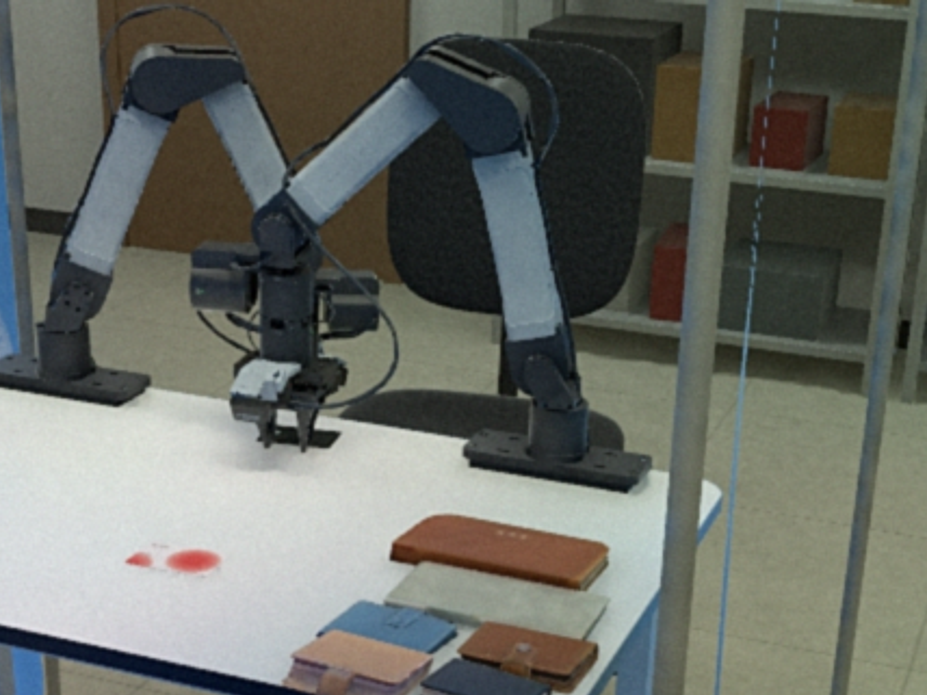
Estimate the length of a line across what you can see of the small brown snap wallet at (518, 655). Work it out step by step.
Physical span ≈ 10.8 cm
Opposite edges: (463, 644), (588, 669)
Span in pixels = √((588 − 463)² + (669 − 644)²) = 127 px
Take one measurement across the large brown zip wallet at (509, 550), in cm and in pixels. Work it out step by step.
Physical span ≈ 20.1 cm
Opposite edges: (402, 534), (608, 566)
Span in pixels = √((608 − 402)² + (566 − 534)²) = 208 px
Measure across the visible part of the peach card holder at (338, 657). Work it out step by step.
Physical span ≈ 10.6 cm
Opposite edges: (291, 653), (415, 686)
Span in pixels = √((415 − 291)² + (686 − 653)²) = 128 px
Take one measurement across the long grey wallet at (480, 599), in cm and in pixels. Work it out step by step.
Physical span ≈ 18.9 cm
Opposite edges: (398, 584), (597, 622)
Span in pixels = √((597 − 398)² + (622 − 584)²) = 203 px
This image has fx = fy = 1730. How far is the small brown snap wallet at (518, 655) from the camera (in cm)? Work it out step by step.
Depth = focal length × physical span / span in pixels = 1730 × 10.8 / 127 = 147.1 cm
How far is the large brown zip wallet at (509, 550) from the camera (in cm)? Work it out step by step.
Depth = focal length × physical span / span in pixels = 1730 × 20.1 / 208 = 167.2 cm
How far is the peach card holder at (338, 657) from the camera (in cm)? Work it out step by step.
Depth = focal length × physical span / span in pixels = 1730 × 10.6 / 128 = 143.3 cm
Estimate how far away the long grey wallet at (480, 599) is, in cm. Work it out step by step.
Depth = focal length × physical span / span in pixels = 1730 × 18.9 / 203 = 161.1 cm
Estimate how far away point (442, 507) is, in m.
1.78
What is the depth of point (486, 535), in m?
1.68
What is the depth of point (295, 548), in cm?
168.1
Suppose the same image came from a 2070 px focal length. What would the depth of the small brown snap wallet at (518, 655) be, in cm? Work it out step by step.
Depth = focal length × physical span / span in pixels = 2070 × 10.8 / 127 = 176.0 cm
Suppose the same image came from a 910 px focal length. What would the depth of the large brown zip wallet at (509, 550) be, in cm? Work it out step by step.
Depth = focal length × physical span / span in pixels = 910 × 20.1 / 208 = 87.9 cm
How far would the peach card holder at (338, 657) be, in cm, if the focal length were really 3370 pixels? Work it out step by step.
Depth = focal length × physical span / span in pixels = 3370 × 10.6 / 128 = 279.1 cm
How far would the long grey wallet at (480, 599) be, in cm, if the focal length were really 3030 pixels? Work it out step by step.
Depth = focal length × physical span / span in pixels = 3030 × 18.9 / 203 = 282.1 cm
